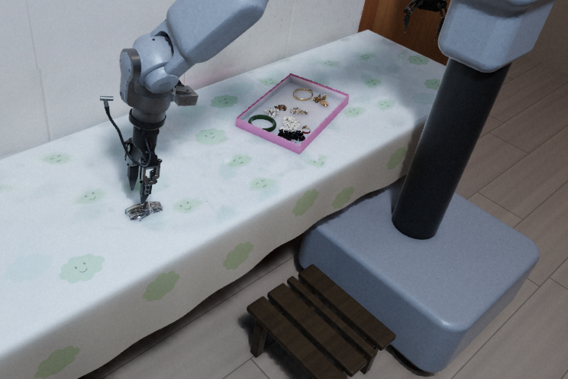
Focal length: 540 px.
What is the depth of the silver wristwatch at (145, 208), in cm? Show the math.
Real size ≈ 7.6 cm
Edge pixels: (129, 216), (160, 202)
Apparent size = √((160 - 129)² + (216 - 202)²) = 34 px
Distance from the camera = focal length × real size / apparent size = 540 × 7.6 / 34 = 120.7 cm
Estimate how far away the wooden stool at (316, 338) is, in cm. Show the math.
Real size ≈ 29.2 cm
Edge pixels: (267, 296), (356, 372)
Apparent size = √((356 - 267)² + (372 - 296)²) = 117 px
Distance from the camera = focal length × real size / apparent size = 540 × 29.2 / 117 = 134.8 cm
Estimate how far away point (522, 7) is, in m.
1.019
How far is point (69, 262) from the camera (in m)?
1.038
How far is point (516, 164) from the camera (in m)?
2.277
